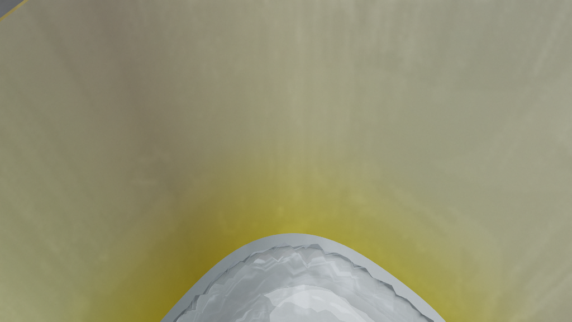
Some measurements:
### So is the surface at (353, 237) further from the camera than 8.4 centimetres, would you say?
Yes

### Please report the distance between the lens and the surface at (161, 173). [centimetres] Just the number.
9

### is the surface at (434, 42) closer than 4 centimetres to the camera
No

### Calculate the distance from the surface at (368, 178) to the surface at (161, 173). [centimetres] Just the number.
3

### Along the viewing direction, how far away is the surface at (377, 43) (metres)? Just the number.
0.07

